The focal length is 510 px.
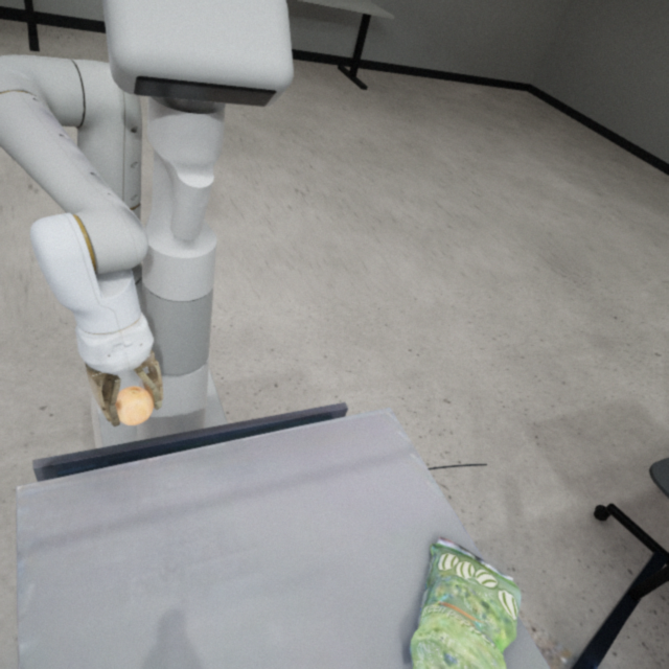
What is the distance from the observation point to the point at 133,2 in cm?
58.4

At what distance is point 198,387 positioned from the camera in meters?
1.190

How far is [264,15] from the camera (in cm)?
65.1

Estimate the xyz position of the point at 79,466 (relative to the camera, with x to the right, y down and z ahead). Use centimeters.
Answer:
(-44.9, 23.3, 89.3)

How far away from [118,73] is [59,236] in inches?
8.63

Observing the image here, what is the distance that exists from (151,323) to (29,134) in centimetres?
43.9

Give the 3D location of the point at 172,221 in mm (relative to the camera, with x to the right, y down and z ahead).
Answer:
(-277, -195, 869)

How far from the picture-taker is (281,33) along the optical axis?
662 mm

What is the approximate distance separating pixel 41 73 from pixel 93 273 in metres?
0.391

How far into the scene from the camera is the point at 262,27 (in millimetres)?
650

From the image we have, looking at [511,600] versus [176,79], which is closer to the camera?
[176,79]

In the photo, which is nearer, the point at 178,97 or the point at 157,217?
the point at 178,97

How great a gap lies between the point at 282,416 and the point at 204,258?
0.361 m

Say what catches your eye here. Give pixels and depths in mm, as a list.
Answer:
- orange (129, 410): 730 mm
- green chip bag (462, 638): 626 mm

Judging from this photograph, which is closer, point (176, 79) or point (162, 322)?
point (176, 79)

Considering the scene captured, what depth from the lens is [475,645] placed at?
0.625m

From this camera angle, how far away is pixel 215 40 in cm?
62.5

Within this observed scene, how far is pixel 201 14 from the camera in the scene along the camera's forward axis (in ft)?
2.025
